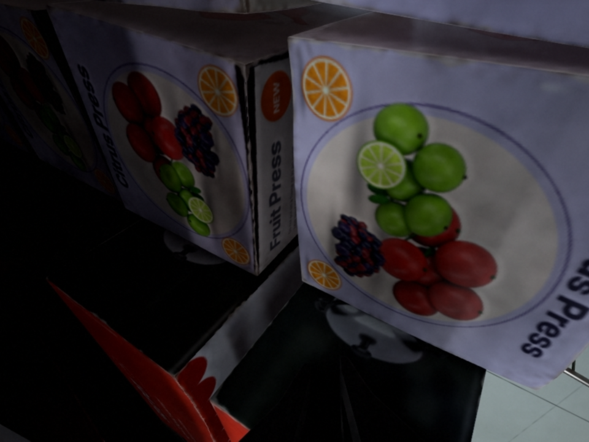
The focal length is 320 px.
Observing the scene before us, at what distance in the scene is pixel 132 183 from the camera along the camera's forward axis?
0.639 feet

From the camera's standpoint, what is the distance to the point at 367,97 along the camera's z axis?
3.53 inches

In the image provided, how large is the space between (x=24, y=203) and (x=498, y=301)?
1.962 ft

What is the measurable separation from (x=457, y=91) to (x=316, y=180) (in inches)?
2.23

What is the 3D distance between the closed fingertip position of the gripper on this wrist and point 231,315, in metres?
0.058

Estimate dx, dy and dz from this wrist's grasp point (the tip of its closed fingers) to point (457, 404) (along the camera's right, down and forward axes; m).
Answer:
(0.053, 0.012, -0.009)

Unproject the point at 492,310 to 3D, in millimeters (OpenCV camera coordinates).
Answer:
(68, 30, 104)

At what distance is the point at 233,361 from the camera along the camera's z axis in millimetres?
186

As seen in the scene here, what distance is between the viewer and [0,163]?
458 mm

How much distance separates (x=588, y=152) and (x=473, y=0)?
0.136ft

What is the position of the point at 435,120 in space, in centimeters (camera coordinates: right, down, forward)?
(3.7, -2.7, 8.1)

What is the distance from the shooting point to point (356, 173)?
106 mm

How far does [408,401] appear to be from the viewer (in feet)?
0.424

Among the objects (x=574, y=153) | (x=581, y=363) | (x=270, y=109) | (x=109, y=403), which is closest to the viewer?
(x=574, y=153)

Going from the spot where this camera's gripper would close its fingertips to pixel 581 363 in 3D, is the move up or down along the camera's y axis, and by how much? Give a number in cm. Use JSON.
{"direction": "down", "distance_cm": 47.7}

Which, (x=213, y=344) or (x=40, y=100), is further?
(x=40, y=100)

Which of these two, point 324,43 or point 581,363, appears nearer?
point 324,43

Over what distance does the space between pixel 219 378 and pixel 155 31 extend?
16.6cm

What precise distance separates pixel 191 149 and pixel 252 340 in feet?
0.380

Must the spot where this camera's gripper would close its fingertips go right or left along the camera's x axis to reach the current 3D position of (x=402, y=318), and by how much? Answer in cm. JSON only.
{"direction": "right", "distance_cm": 3.3}

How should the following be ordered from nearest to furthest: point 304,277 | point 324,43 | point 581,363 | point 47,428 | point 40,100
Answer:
point 324,43 → point 304,277 → point 40,100 → point 47,428 → point 581,363

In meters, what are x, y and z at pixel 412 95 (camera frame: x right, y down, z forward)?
(0.031, -0.033, 0.082)

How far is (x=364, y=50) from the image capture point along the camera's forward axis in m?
0.083

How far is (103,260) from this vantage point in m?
0.203

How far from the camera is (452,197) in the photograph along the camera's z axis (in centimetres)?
9.0

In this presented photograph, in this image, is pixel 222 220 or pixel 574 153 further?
pixel 222 220

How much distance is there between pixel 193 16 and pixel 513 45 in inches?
5.06
